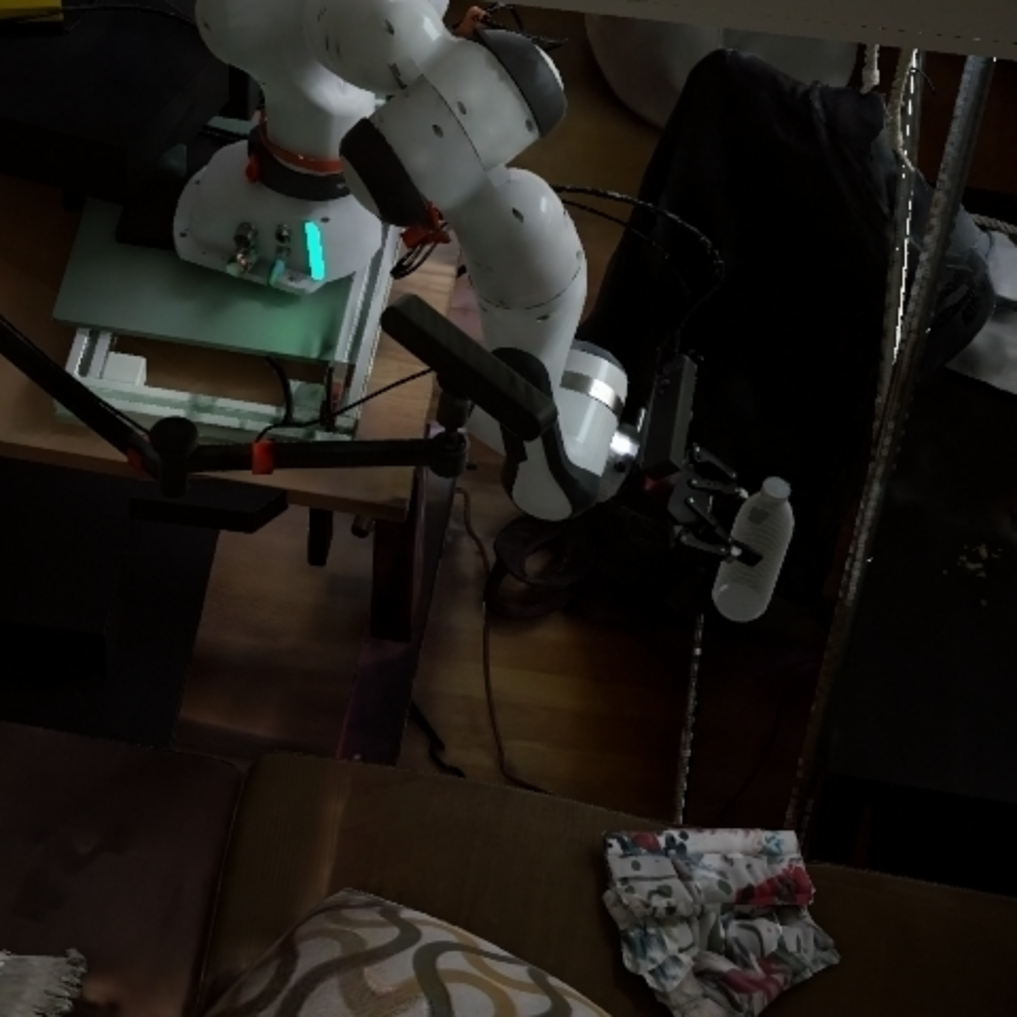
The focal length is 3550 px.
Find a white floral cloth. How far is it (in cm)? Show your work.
Pixel: (700, 954)
Edge pixels: (617, 922), (813, 922)
Apparent size = 813 − 617 = 196 px
Actual size ≈ 20.2 cm
Distance from the camera = focal length × actual size / apparent size = 3550 × 20.2 / 196 = 365.9 cm
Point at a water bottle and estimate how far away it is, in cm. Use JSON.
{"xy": [734, 600], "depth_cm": 375.1}
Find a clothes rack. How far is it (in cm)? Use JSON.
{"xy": [979, 70], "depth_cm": 305.1}
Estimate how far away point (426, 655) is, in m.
4.42
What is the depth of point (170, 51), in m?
3.83
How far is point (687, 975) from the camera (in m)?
3.57
